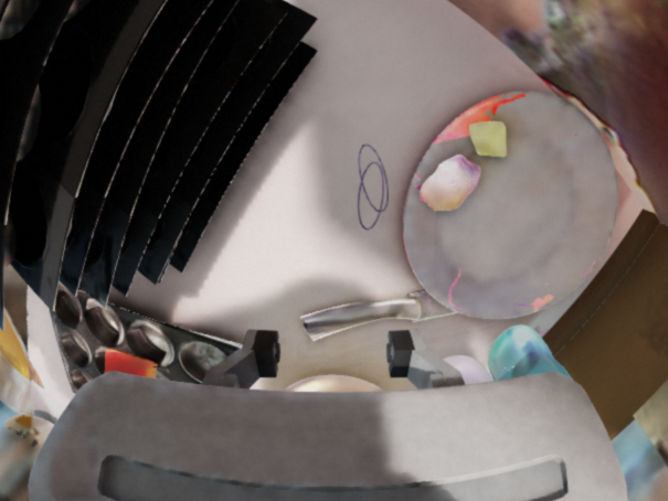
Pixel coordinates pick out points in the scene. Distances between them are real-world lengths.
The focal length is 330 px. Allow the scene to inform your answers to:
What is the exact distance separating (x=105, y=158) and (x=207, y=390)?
133mm

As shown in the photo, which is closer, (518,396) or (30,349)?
(518,396)

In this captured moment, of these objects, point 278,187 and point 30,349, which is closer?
point 278,187

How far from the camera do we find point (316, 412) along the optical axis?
9.9 centimetres

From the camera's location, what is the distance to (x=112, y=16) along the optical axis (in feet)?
0.313

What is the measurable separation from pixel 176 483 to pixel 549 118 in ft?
1.175

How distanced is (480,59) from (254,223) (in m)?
0.273

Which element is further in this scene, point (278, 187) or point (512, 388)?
point (278, 187)

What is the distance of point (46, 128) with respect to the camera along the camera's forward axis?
12.7cm

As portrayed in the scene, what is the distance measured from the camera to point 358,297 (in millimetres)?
340

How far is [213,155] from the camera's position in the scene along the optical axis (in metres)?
0.223

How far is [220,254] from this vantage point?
34.0 cm

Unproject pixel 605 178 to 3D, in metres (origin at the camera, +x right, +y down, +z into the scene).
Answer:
(0.274, -0.072, 0.251)

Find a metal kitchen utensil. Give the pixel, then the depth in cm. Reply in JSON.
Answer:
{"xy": [337, 319], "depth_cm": 33.7}

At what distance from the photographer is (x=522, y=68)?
0.248m

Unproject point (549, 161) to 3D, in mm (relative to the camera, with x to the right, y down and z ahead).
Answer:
(211, -87, 270)

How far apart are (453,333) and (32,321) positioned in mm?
702

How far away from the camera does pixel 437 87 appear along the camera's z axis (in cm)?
26.6
